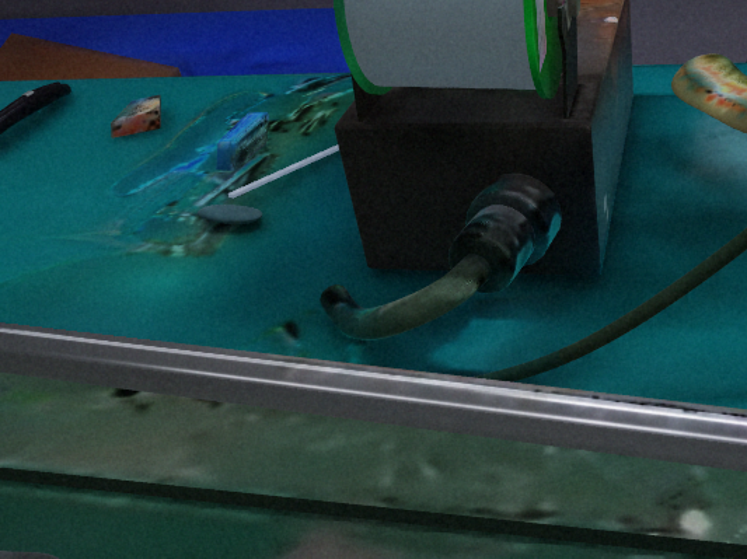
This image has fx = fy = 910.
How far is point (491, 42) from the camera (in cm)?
30.0
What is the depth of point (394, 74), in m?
0.32
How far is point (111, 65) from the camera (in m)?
2.01
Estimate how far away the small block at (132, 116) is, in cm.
53.9
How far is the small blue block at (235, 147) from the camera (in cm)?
51.3
